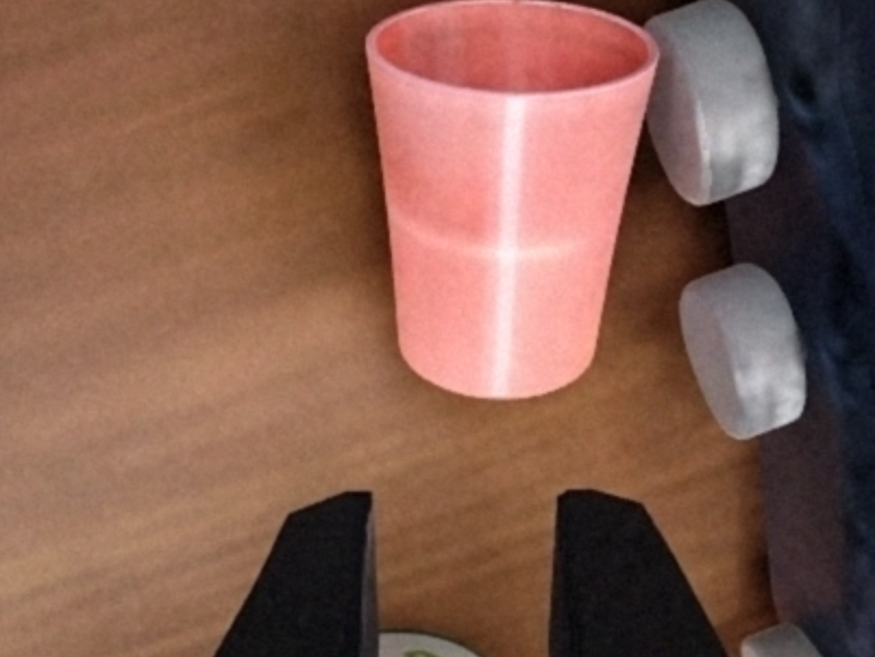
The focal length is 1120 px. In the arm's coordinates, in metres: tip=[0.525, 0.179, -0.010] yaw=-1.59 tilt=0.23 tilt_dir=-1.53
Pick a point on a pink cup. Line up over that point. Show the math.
Pink cup: pixel (466, 209)
Going straight down, the gripper lands at: (378, 328)
Gap right in the image ≈ 0.007 m
Gap up in the image ≈ 0.036 m
Image right, in the arm's axes = (cos(yaw), sin(yaw)) = (cos(-1.59), sin(-1.59)) = (-0.019, -1.000)
Image up, in the arm's axes = (-sin(yaw), cos(yaw)) = (1.000, -0.019)
Move = gap right × image right + gap up × image up = 0.007 × (-0.019, -1.000) + 0.036 × (1.000, -0.019) = (0.036, -0.008) m
New position = tip + move = (0.525, 0.179) + (0.036, -0.008) = (0.561, 0.171) m
Length of the move = √(0.036² + (-0.008)²) = 0.037 m
Lined up before the move (within 0.02 m)? 0.037 ≥ 0.02, so no
